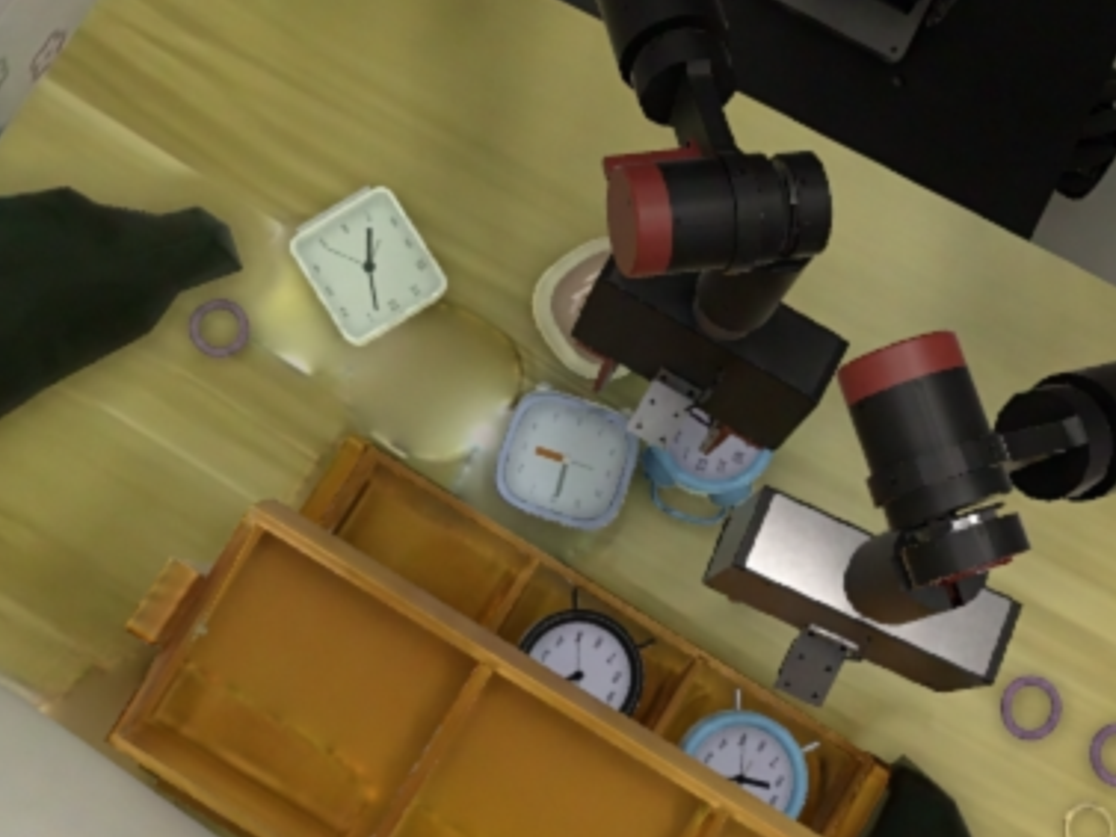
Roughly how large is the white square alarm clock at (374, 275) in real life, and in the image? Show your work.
Actual size ~ 9.1 cm
Endpoints: (331, 207), (402, 319)
Size in the image = sqrt((402 - 331)**2 + (319 - 207)**2) = 133 px
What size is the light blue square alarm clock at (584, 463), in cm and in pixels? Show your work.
Actual size ~ 8.9 cm
Endpoints: (503, 436), (630, 478)
Size in the image = sqrt((630 - 503)**2 + (478 - 436)**2) = 134 px
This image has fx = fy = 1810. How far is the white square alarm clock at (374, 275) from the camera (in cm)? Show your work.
Distance = focal length * actual size / size in the image = 1810 * 9.1 / 133 = 123.8 cm
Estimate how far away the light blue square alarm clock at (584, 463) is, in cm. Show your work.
Distance = focal length * actual size / size in the image = 1810 * 8.9 / 134 = 120.2 cm
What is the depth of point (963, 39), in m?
1.784
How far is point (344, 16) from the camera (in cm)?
129.3
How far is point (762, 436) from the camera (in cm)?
105.4
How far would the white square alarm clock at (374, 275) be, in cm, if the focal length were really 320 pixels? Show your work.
Distance = focal length * actual size / size in the image = 320 * 9.1 / 133 = 21.9 cm
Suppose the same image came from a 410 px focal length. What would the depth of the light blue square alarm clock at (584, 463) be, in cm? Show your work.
Distance = focal length * actual size / size in the image = 410 * 8.9 / 134 = 27.2 cm
